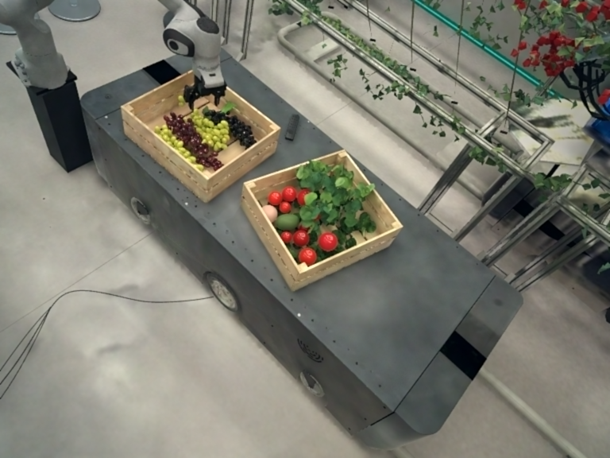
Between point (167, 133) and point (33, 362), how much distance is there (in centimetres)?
97.8

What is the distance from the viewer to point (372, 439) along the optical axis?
64.83 inches

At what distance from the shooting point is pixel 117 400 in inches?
66.43

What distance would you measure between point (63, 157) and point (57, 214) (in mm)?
257

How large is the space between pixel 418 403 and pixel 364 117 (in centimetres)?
184.0

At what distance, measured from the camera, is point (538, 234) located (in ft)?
7.650

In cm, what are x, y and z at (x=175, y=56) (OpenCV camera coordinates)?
(-57.7, -76.7, 204.6)

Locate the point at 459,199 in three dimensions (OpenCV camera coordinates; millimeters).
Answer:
(875, -169, 2608)

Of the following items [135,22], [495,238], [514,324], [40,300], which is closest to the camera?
[40,300]

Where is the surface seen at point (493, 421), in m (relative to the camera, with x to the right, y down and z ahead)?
(0.798, 0.815, 1.948)

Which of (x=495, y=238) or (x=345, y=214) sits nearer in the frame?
(x=345, y=214)

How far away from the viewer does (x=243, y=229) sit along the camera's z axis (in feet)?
5.372

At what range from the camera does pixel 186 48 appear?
143.2cm

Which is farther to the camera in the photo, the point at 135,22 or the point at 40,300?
the point at 135,22

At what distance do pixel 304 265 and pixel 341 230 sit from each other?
10.95 inches

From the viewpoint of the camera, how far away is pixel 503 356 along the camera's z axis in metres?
2.127

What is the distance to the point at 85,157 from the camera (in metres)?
2.167

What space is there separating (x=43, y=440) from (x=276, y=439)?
803 mm

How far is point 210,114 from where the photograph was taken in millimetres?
1802

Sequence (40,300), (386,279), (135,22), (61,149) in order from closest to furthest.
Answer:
(386,279) < (40,300) < (61,149) < (135,22)

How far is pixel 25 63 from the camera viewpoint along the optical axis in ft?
5.596

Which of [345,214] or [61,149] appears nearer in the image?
[345,214]

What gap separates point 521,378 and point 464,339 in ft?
2.364
